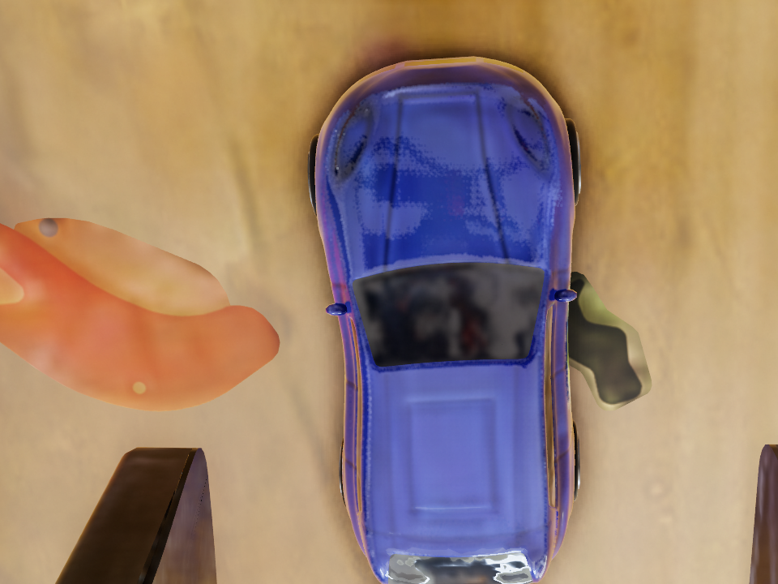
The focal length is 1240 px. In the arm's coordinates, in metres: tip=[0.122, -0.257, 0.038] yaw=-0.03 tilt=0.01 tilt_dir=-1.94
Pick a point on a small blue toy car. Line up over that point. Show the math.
Small blue toy car: at (464, 231)
Spot straight below the gripper: (471, 386)
Gap right in the image ≈ -0.002 m
Gap up in the image ≈ 0.018 m
Image right, in the arm's axes = (cos(yaw), sin(yaw)) = (cos(-0.03), sin(-0.03)) = (1.000, -0.030)
Image up, in the arm's axes = (-sin(yaw), cos(yaw)) = (0.030, 1.000)
Move = gap right · image right + gap up · image up = -0.002 · (1.000, -0.030) + 0.018 · (0.030, 1.000) = (-0.001, 0.018) m
Goal = tip + move = (0.122, -0.257) + (-0.001, 0.018) = (0.121, -0.239) m
Length of the move = √((-0.001)² + 0.018²) = 0.018 m
Lined up before moving (within 0.02 m)? 0.018 < 0.02, so yes
